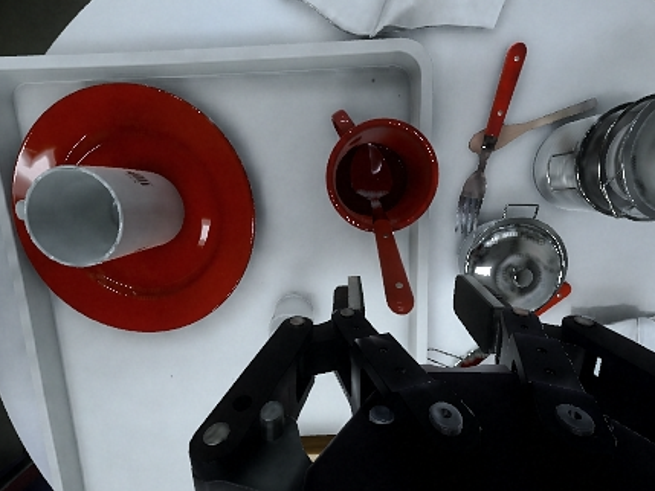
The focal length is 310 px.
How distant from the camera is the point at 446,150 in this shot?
32.6 centimetres

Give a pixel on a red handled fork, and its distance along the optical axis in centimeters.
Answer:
[504,93], 29.9 centimeters

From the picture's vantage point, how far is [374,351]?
0.089 metres

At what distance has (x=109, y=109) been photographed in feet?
1.019

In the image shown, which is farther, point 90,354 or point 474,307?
point 90,354

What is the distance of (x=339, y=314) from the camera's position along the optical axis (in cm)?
12.0

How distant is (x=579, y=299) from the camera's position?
1.142 ft

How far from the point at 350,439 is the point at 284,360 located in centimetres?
3.2

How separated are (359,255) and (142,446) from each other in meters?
0.365

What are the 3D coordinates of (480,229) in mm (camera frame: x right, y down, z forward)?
(160, -17, 325)

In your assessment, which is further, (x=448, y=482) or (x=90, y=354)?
(x=90, y=354)

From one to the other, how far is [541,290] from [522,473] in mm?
289

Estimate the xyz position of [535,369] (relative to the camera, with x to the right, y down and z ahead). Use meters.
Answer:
(0.054, 0.032, 0.080)

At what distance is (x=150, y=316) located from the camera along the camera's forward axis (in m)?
0.349

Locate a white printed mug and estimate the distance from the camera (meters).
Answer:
[124,205], 0.250 meters

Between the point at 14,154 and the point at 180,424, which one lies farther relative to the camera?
the point at 180,424

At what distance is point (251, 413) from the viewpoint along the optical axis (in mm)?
76

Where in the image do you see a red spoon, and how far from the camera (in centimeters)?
[371,185], 30.9 centimeters

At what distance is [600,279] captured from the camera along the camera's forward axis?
1.126ft

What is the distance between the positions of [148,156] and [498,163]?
1.213 feet
